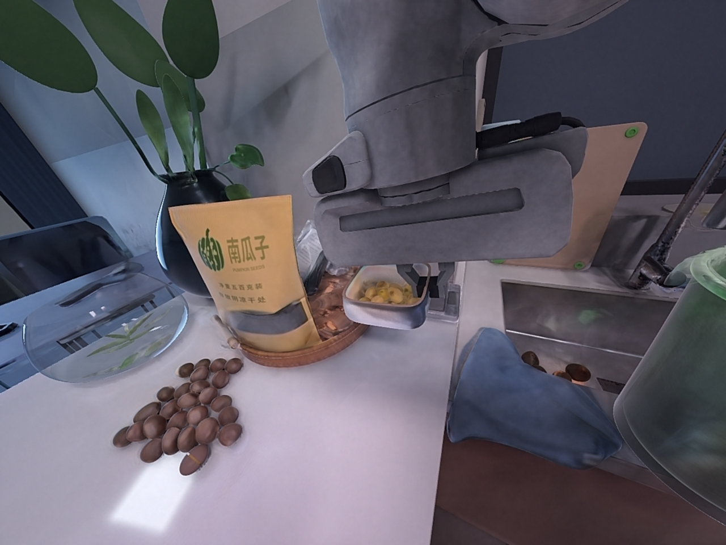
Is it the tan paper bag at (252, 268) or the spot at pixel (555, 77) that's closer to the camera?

the tan paper bag at (252, 268)

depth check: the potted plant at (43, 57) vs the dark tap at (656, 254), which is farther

the dark tap

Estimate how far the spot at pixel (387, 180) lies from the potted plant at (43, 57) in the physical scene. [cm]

approx. 50.0 centimetres

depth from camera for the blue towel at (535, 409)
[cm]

approx. 35.0 centimetres

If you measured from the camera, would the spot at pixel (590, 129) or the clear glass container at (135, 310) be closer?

the clear glass container at (135, 310)

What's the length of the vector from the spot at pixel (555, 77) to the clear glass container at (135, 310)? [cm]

approx. 124.2 centimetres

